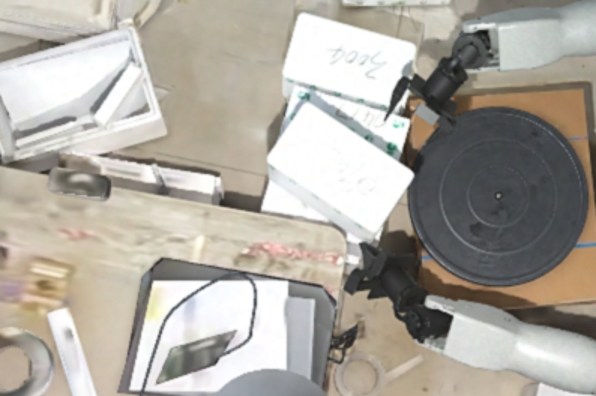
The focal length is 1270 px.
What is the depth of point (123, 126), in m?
2.772
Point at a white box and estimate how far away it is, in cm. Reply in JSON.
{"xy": [320, 162], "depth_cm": 242.5}
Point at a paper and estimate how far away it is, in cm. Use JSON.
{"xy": [231, 311], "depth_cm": 237.1}
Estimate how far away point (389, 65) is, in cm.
263.2
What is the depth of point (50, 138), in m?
2.765
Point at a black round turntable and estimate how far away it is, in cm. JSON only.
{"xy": [499, 170], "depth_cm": 279.7}
